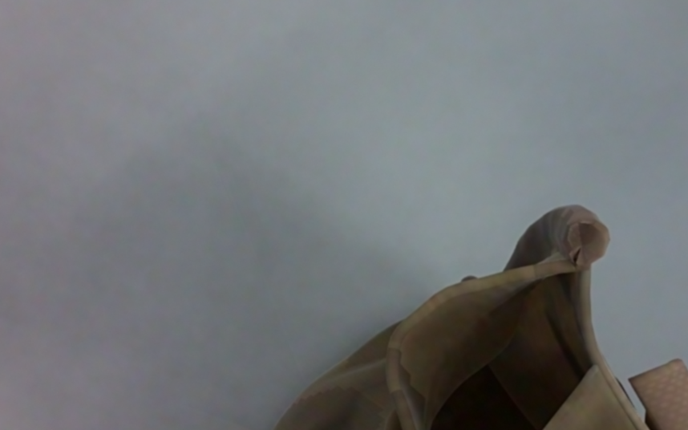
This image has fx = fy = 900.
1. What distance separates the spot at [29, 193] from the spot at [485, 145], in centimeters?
20.5
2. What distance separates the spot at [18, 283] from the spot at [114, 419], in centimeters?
7.3
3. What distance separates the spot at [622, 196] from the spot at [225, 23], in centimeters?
19.7
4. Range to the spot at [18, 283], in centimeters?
39.2
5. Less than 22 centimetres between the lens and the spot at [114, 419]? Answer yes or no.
No.
